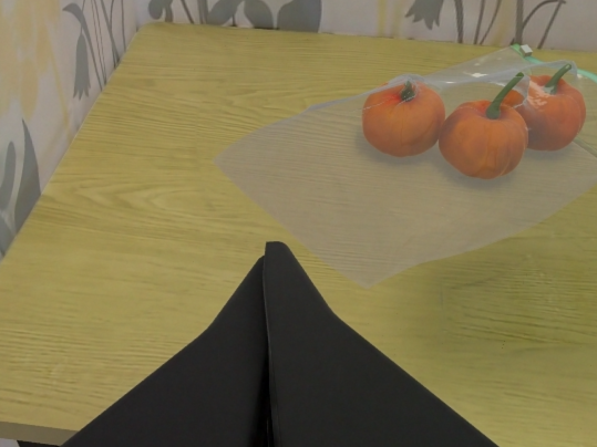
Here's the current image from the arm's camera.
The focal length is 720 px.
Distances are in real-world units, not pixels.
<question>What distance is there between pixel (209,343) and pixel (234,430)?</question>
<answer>0.02 m</answer>
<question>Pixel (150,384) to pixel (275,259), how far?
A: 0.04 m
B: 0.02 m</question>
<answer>A: 0.04 m</answer>
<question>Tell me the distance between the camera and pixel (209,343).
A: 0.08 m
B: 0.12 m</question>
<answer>A: 0.08 m</answer>
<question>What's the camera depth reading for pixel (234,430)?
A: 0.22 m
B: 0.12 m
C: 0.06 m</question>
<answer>C: 0.06 m</answer>
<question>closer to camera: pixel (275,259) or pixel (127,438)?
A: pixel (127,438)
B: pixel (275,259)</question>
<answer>A: pixel (127,438)</answer>
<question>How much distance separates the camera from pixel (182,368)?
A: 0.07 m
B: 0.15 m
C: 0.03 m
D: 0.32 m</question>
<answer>A: 0.07 m</answer>
